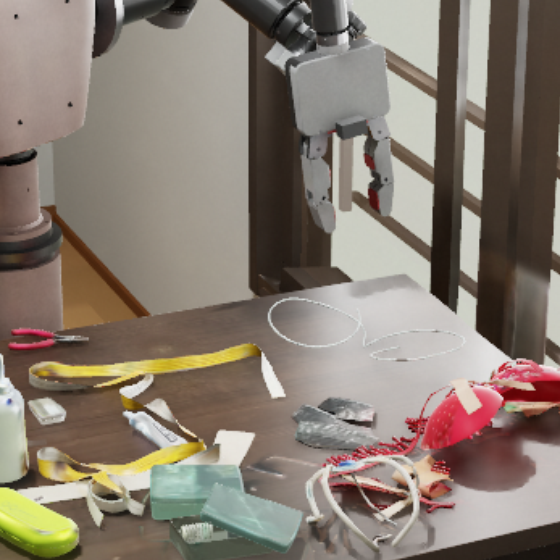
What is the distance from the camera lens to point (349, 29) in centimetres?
349.5

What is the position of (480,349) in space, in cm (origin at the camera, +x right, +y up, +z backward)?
(28.9, -10.1, -333.7)

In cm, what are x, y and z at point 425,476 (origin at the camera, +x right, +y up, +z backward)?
(18.5, -25.0, -292.3)

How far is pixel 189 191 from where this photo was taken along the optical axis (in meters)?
4.91

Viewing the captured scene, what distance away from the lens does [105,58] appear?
17.408 ft

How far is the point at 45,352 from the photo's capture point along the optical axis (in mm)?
3319

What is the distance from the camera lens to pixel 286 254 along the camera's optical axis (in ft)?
14.96

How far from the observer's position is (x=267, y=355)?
331.3 centimetres

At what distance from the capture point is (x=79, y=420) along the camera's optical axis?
3.12m

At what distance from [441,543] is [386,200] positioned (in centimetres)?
78.7

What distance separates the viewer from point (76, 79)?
3.36 metres

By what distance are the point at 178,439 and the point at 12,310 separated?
1.611 feet

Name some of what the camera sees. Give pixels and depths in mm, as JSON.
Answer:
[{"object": "translucent green lid", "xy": [270, 523], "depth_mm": 2781}, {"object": "open green box", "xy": [215, 544], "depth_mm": 2753}, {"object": "yellow tape measure", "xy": [47, 467], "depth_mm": 2961}, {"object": "glue bottle", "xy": [0, 410], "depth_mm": 2901}]
